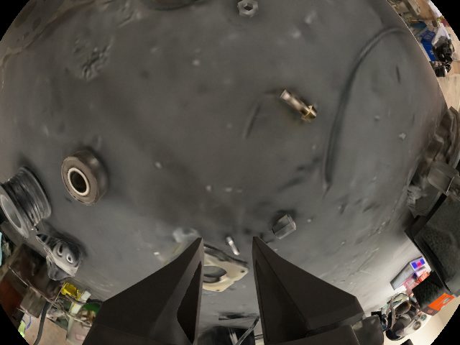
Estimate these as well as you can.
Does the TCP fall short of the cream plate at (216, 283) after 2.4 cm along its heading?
no
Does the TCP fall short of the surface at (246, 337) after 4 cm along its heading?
no
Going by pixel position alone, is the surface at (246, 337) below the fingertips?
yes
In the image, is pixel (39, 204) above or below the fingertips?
above
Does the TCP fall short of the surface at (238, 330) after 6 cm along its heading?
no
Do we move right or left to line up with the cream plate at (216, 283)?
left
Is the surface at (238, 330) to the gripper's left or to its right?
right
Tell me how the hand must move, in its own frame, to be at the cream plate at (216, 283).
left 0.4 in, down 2.3 in, forward 0.4 in
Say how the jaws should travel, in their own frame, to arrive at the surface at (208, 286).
left 0.7 in, down 2.5 in, forward 0.4 in
